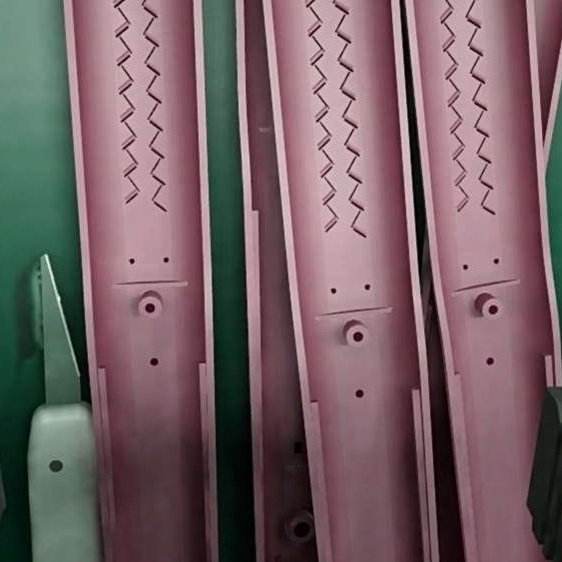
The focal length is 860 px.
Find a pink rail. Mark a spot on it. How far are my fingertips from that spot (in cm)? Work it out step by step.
Where the fingertips would meet: pixel (268, 444), depth: about 12.9 cm
Pink rail: pixel (349, 42), depth: about 18.9 cm
Ahead = object depth - fingertip depth = 18.9 - 12.9 = 6.0 cm
Right of the fingertips: about 1.6 cm
Down from the fingertips: about -7.5 cm
Distance = sqrt(ahead^2 + right^2 + down^2) = sqrt(6.0^2 + 1.6^2 + (-7.5)^2) = 9.7 cm
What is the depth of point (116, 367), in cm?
20.4
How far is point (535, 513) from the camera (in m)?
0.128
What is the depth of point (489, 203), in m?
0.204
